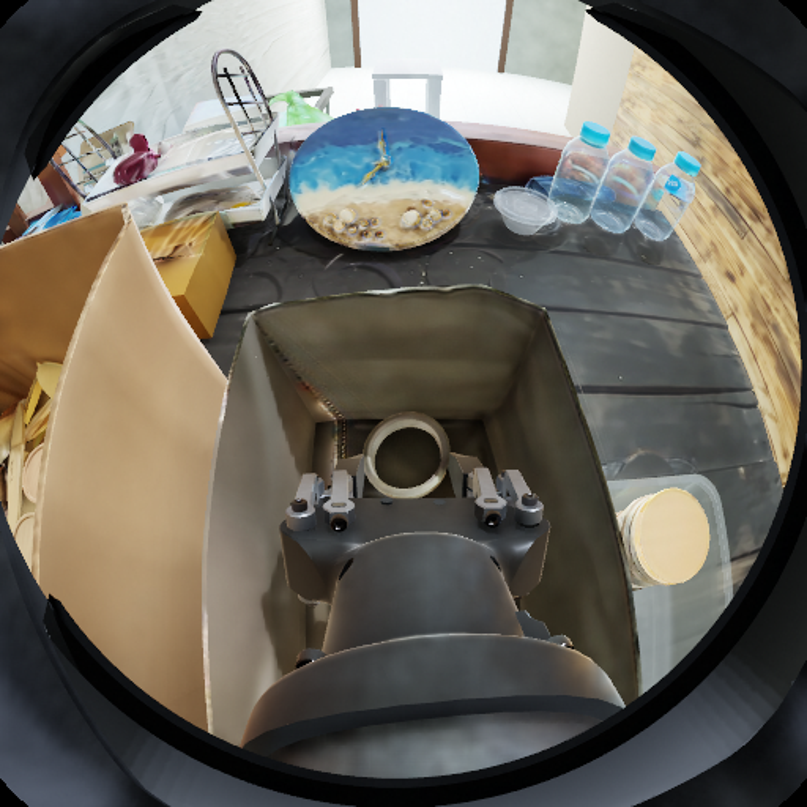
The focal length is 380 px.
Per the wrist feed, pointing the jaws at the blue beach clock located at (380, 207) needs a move up.
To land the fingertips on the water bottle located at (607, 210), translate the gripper 23.8 centimeters to the right, 23.4 centimeters up and 15.7 centimeters forward.
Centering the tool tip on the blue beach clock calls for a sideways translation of 2.1 centimeters to the left.
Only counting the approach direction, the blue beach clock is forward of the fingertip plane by 13.8 centimeters.
